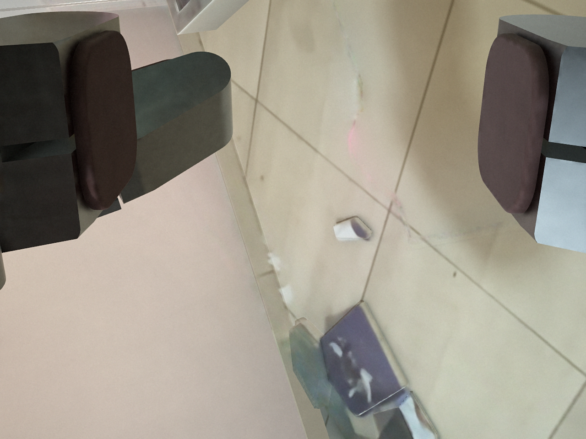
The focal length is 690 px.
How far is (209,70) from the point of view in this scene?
0.242 meters

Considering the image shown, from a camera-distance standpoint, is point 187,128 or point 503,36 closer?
point 503,36

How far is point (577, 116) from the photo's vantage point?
0.107 m

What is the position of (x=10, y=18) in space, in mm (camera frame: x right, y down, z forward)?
(-55, -39, 134)

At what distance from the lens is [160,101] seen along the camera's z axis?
0.767 ft

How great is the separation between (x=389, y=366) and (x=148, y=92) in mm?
1583

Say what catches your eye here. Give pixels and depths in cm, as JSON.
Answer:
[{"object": "purple slab", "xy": [347, 349], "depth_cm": 186.5}]

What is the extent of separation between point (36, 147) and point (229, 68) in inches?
5.32

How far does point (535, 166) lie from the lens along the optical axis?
4.51 inches

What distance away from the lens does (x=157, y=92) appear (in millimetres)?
236

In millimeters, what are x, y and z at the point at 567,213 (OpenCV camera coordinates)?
(45, -1, 113)

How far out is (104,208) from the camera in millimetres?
123

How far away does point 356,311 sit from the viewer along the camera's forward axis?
1.786 meters

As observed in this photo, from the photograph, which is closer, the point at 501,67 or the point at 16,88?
the point at 16,88

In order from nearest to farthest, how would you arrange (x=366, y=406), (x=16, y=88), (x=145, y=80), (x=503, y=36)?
1. (x=16, y=88)
2. (x=503, y=36)
3. (x=145, y=80)
4. (x=366, y=406)

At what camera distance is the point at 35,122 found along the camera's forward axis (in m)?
0.108

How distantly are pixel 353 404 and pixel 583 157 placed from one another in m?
1.878

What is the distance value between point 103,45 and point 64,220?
0.031 metres
